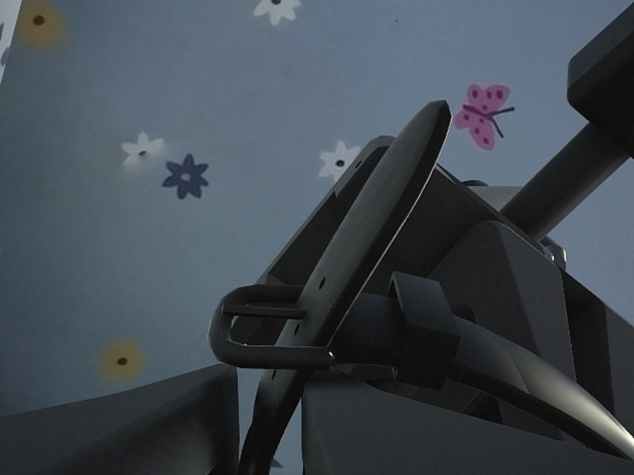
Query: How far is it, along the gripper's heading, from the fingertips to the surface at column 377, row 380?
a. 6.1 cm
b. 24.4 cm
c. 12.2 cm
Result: a
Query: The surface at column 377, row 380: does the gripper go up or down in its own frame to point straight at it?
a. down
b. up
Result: a
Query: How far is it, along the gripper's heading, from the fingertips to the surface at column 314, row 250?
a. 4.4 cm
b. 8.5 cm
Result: b
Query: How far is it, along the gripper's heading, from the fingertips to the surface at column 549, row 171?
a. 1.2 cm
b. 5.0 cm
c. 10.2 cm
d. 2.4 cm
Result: c
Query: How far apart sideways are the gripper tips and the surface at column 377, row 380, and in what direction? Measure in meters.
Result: Right by 0.020 m
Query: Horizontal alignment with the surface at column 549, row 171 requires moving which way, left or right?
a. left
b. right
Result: b
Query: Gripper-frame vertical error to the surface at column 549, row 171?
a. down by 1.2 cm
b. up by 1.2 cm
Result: b
